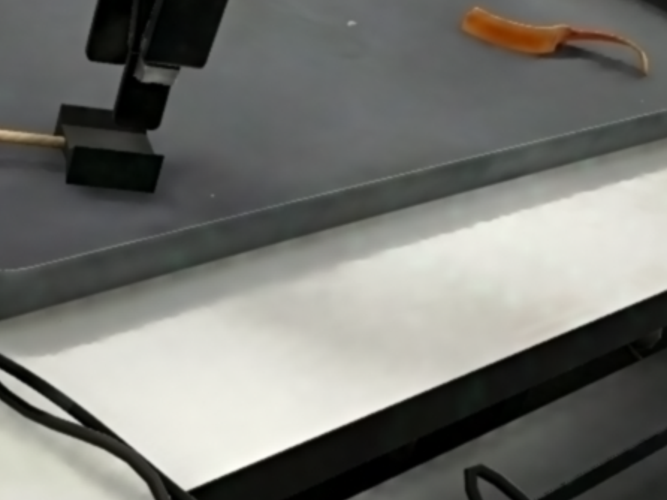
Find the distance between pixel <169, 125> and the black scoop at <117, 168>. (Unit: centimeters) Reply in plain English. Just about 8.8 cm.
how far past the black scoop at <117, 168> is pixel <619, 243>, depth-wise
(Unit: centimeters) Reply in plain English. by 12.8 cm
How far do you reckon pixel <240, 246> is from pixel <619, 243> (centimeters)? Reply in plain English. Around 24.1 cm, point to point.
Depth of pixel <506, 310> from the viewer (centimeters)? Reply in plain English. Approximately 71.6 cm.
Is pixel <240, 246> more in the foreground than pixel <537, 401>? yep
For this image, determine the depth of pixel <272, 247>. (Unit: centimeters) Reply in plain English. I'd say 70.0 cm.
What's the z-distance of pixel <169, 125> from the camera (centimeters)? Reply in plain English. Roughly 77.2 cm from the viewpoint.
